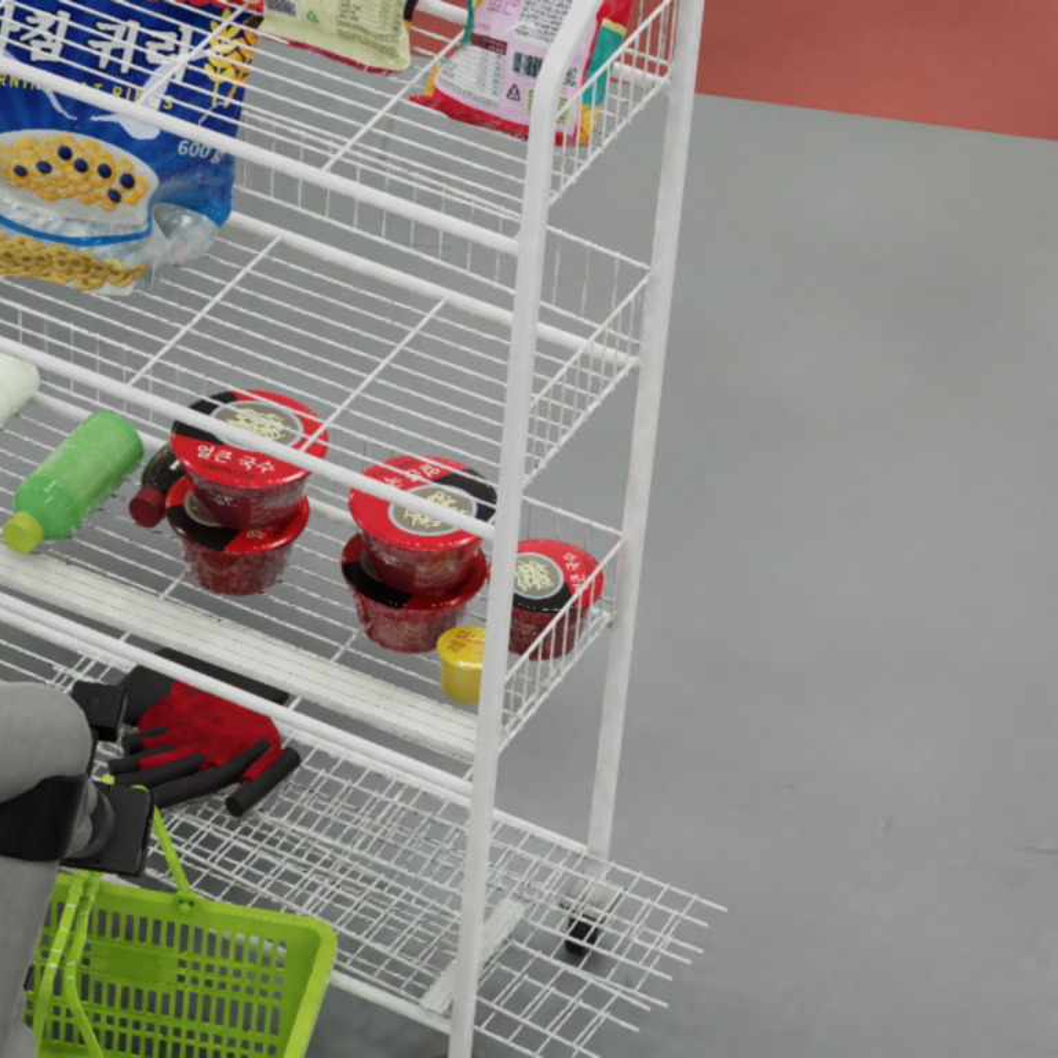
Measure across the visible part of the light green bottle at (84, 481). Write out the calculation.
True size ≈ 6.1 cm
Edge pixels: (53, 451), (104, 501)
Size in the image = √((104 - 53)² + (501 - 451)²) = 71 px
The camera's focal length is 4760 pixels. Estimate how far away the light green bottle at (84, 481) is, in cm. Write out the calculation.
Distance from the camera = focal length · true size / size in the image = 4760 · 6.1 / 71 = 409.0 cm
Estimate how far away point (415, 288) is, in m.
3.913
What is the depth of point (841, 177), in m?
5.181
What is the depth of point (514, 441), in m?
3.597
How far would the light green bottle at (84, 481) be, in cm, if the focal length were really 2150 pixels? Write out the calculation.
Distance from the camera = focal length · true size / size in the image = 2150 · 6.1 / 71 = 184.7 cm
